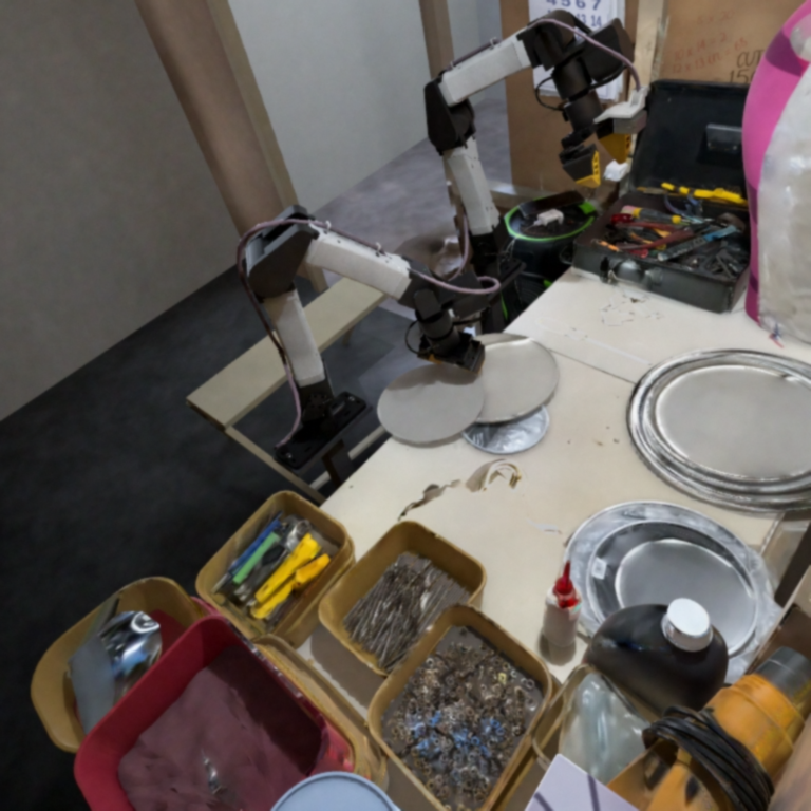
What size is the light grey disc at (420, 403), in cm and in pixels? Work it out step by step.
Physical size ≈ 21.0 cm
Edge pixels: (378, 403), (483, 403)
Size in pixels = 483 - 378 = 105 px
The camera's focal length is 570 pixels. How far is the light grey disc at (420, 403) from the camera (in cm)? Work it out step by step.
Depth = focal length × physical size / size in pixels = 570 × 21.0 / 105 = 114.0 cm
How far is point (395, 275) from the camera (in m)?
0.914
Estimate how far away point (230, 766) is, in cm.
52.9
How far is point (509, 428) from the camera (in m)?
1.057
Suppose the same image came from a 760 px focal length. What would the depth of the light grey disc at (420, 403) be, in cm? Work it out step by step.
Depth = focal length × physical size / size in pixels = 760 × 21.0 / 105 = 152.0 cm
